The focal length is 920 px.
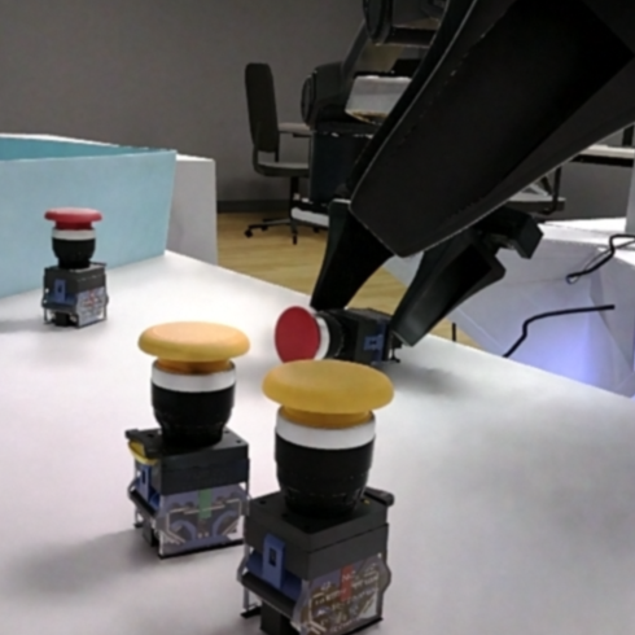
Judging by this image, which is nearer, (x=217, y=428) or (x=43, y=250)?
(x=217, y=428)

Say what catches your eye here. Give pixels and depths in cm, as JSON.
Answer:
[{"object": "yellow button", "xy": [327, 425], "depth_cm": 25.5}, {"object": "red button", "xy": [77, 302], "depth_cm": 60.9}]

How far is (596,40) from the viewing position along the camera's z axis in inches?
8.06

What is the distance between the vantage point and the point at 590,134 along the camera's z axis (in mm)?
201

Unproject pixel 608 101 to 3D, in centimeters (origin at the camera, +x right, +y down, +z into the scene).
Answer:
(6.1, -4.5, 19.7)

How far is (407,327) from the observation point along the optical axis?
0.54 meters

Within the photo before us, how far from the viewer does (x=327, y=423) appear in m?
0.26

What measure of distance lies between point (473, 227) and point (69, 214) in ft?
0.85

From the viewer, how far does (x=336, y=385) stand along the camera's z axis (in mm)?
254

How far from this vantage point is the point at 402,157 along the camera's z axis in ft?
0.70

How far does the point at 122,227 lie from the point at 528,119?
0.66m

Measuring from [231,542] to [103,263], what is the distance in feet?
1.15

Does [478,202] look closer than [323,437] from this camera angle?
Yes

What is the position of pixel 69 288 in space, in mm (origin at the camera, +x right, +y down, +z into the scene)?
(-164, -19, 610)

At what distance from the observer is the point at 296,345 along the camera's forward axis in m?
0.54

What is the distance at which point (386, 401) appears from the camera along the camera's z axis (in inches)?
10.12

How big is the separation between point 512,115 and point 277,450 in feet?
0.37

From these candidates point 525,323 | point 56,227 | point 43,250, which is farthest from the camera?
point 525,323
